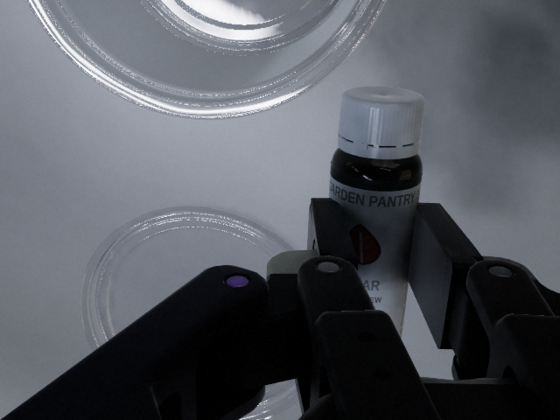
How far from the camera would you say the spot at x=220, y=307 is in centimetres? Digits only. 11.2
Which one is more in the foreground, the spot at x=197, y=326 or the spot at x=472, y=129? spot at x=197, y=326
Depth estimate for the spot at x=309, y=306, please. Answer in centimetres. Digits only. 11.5
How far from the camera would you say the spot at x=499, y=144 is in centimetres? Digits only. 26.6
